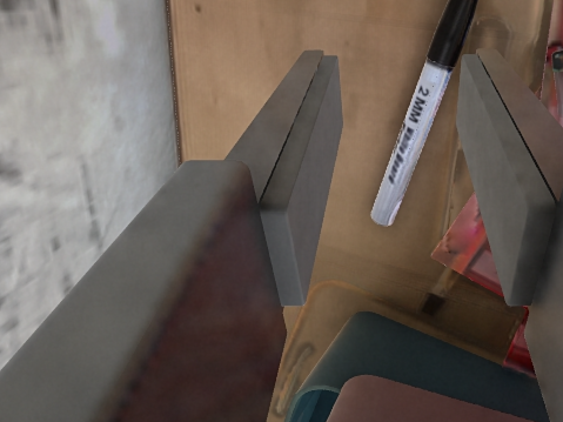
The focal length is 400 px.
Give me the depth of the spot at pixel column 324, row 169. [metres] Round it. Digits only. 0.07
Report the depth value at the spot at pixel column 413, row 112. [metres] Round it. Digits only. 0.19
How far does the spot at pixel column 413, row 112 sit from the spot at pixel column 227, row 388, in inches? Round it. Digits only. 7
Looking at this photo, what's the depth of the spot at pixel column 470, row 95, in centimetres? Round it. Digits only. 6
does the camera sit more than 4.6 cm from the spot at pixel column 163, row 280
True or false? False
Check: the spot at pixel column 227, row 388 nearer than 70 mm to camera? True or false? True
